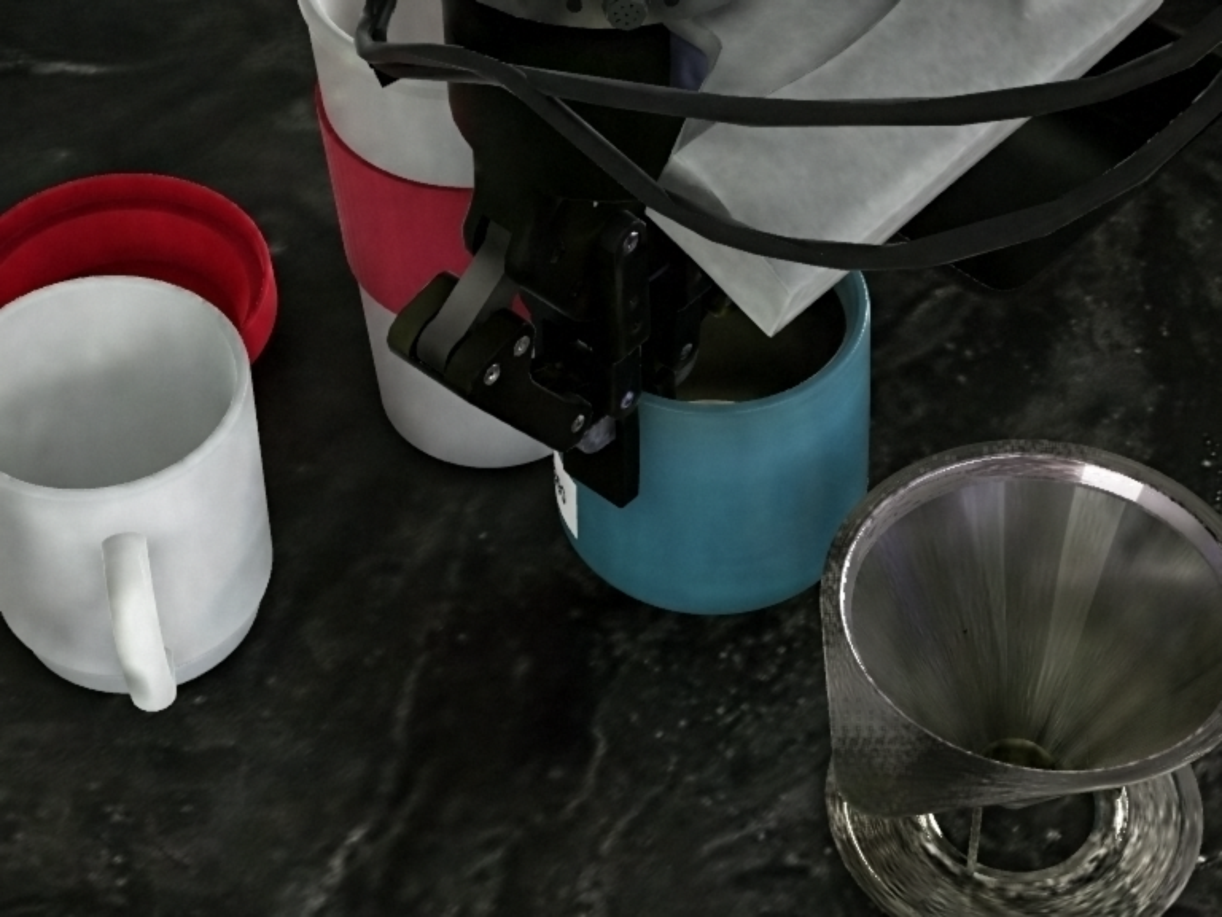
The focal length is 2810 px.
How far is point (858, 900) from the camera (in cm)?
72.6
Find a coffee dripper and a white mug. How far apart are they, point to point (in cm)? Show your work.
Coffee dripper: pixel (1074, 658), depth ≈ 73.0 cm
White mug: pixel (172, 414), depth ≈ 78.0 cm
Difference in the image plane ≈ 25.0 cm
Depth difference = 78.0 − 73.0 = 5.0 cm
Total distance = √(difference in the image plane² + depth difference²) = √(25.0² + 5.0²) = 25.5 cm
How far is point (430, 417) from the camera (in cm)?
81.1
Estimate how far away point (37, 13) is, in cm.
96.6
